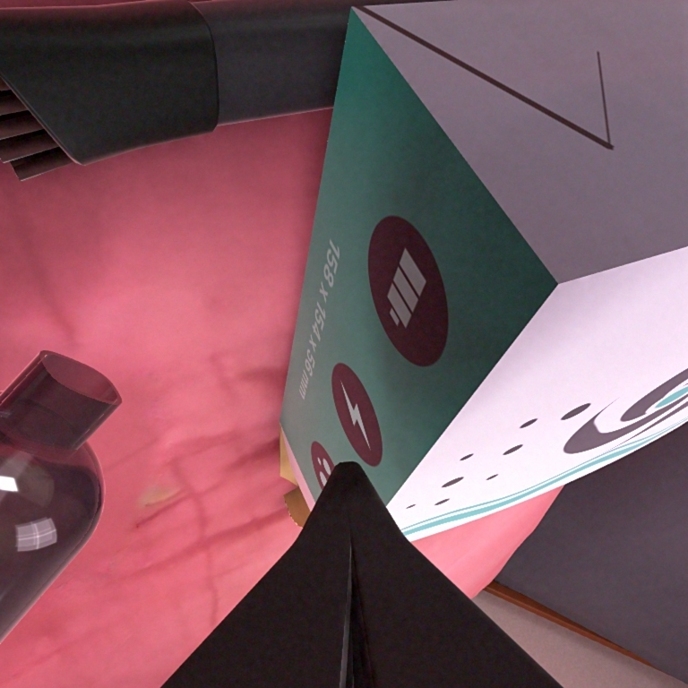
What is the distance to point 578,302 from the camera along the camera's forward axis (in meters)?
0.069

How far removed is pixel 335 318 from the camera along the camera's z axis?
0.129m

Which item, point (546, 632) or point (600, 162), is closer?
point (600, 162)

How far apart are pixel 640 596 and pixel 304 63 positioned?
3.088ft

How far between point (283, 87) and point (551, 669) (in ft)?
3.601

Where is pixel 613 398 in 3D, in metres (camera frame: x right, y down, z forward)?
(0.061, 0.012, 0.128)

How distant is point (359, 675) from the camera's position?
0.090m

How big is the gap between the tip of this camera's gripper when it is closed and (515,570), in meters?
0.928

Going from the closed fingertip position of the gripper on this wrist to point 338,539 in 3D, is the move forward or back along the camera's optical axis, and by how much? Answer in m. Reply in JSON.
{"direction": "back", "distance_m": 0.038}

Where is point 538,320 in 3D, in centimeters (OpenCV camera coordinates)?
(2.4, -0.3, 6.9)

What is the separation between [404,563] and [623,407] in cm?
9.5

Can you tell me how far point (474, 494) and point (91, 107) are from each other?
0.136 metres

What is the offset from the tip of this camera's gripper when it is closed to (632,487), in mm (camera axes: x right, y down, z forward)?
(368, 155, 607)

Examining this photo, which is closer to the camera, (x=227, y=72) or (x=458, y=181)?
(x=458, y=181)

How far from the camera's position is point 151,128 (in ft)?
0.339

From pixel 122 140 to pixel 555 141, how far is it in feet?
0.243

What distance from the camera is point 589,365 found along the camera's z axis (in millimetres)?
98

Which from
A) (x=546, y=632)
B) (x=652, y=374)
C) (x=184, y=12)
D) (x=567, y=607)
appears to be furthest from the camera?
(x=546, y=632)

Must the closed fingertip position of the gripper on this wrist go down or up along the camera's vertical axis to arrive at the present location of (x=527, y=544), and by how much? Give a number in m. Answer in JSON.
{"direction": "down", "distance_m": 0.282}

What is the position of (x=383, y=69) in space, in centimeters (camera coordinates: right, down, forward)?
(0.6, -4.0, 8.3)

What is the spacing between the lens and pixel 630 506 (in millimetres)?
741

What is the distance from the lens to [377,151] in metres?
0.091

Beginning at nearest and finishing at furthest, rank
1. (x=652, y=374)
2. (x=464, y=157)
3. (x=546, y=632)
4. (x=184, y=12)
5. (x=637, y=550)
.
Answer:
(x=464, y=157)
(x=184, y=12)
(x=652, y=374)
(x=637, y=550)
(x=546, y=632)

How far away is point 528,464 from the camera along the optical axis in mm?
157

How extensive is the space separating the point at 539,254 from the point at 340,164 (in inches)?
2.05

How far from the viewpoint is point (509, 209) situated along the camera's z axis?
0.067m

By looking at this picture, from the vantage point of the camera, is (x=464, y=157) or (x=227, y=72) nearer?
(x=464, y=157)
